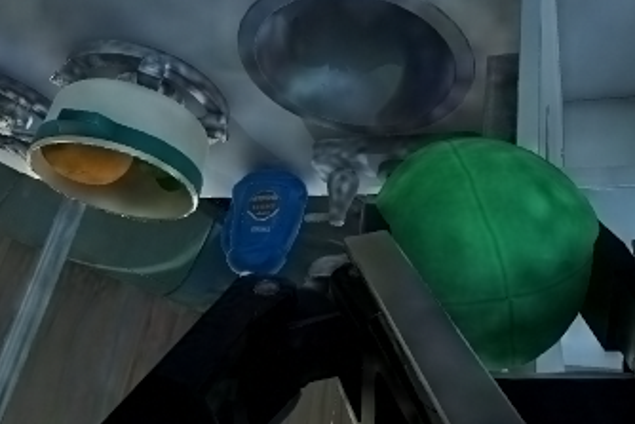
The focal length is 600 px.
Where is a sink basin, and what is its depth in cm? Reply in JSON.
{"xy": [289, 54], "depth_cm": 47.1}
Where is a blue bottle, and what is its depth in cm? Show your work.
Location: (265, 213)
Edges: (249, 271), (276, 169)
Size in the image = sqrt((276 - 249)^2 + (271 - 169)^2) = 106 px
Real size ≈ 10.0 cm
Depth = focal length * real size / size in the image = 600 * 10.0 / 106 = 56.6 cm
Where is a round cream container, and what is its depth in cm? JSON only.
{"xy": [111, 111], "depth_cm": 41.6}
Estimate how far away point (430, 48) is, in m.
0.46
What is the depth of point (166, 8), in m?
0.40
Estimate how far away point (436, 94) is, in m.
0.46
